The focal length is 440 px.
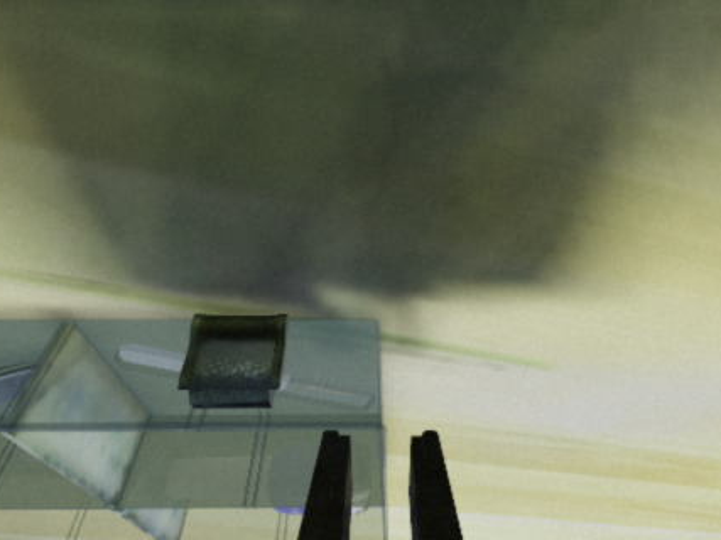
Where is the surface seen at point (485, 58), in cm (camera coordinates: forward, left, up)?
(8.1, -2.3, 4.0)

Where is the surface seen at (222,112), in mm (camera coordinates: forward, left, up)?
(90, 28, 32)

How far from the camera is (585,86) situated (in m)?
0.08

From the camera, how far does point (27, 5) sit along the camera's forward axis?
78 mm

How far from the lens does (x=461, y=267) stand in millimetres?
121

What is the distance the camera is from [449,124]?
0.297 feet

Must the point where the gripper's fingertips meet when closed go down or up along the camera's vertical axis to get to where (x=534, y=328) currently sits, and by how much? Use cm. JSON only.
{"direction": "up", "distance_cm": 3.4}

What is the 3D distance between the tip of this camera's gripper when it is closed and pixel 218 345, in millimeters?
55

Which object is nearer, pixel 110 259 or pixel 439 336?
pixel 110 259

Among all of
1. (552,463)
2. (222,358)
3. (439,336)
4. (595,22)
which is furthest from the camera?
(552,463)

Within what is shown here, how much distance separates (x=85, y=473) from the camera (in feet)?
0.48

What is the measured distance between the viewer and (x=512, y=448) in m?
0.21

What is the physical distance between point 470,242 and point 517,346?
0.05 m

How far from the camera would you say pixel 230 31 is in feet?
0.26

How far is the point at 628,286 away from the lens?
0.408 feet

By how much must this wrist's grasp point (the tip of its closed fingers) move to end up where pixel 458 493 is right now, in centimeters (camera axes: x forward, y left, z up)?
(13.6, -5.3, -7.9)

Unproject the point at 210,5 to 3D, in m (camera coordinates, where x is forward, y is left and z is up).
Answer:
(0.077, 0.026, 0.046)

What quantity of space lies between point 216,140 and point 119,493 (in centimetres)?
14.1

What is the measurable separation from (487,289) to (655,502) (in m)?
0.24

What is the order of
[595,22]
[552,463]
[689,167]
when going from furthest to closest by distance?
1. [552,463]
2. [689,167]
3. [595,22]

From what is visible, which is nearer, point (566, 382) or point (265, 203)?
point (265, 203)

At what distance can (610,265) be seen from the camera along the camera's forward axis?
4.67 inches

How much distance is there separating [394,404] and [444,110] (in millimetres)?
125

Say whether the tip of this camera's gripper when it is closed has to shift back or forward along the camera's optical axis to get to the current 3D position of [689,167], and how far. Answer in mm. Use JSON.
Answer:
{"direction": "back", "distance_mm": 25}

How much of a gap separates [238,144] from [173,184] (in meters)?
0.02
